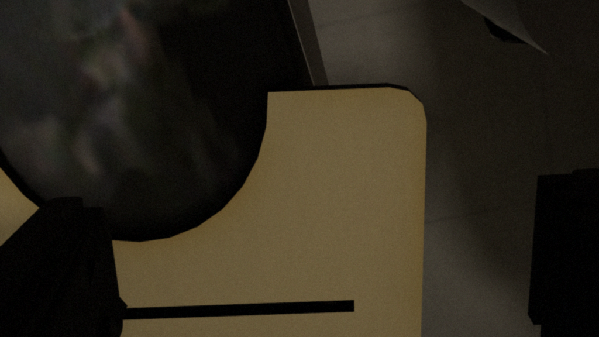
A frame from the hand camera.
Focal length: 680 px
measured depth of point [123, 1]: 4.2 inches
measured depth of point [283, 233]: 4.6 inches
measured depth of point [447, 253]: 38.4 inches
